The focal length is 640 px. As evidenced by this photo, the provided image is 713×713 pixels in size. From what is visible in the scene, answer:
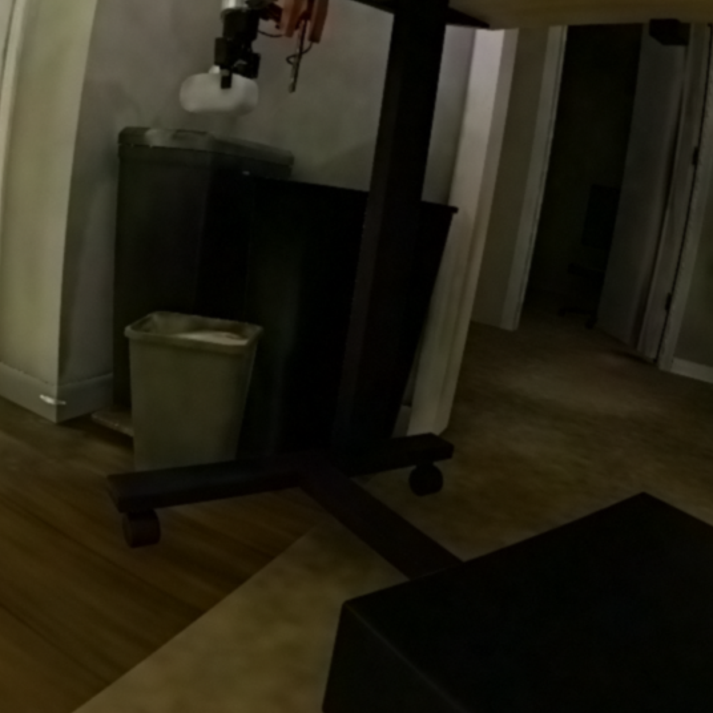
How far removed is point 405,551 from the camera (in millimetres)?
799

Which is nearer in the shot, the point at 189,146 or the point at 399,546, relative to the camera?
the point at 399,546

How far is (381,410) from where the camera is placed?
3.662 ft

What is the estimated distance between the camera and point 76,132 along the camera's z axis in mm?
1119

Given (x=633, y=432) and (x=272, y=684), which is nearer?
(x=272, y=684)

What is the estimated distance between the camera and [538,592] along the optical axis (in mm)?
516

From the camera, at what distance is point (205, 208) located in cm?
114.9

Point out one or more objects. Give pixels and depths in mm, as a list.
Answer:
- small grey bin (169, 391): 1038 mm
- white rounded block (200, 99): 1225 mm

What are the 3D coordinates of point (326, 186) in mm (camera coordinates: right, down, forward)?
(-50, -291, 1077)

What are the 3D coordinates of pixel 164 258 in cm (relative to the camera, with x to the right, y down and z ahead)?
(-36.7, -18.8, 118.2)

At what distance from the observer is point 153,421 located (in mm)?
1053

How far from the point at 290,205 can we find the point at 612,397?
1552 millimetres

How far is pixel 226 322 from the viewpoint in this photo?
3.848ft

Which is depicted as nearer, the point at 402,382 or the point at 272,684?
the point at 272,684

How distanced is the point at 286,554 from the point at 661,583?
22.75 inches

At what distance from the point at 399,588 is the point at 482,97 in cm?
113.8

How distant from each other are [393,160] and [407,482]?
63.9cm

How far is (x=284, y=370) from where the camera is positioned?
1213 mm
